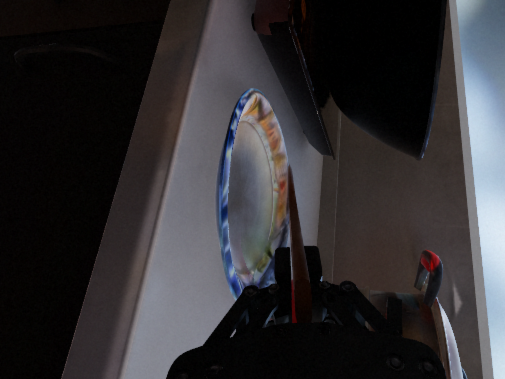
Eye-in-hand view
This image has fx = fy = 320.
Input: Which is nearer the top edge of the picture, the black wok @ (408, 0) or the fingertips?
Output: The black wok @ (408, 0)
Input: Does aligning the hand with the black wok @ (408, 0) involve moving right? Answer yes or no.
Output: Yes
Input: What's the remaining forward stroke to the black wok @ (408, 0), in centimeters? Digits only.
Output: 20.2
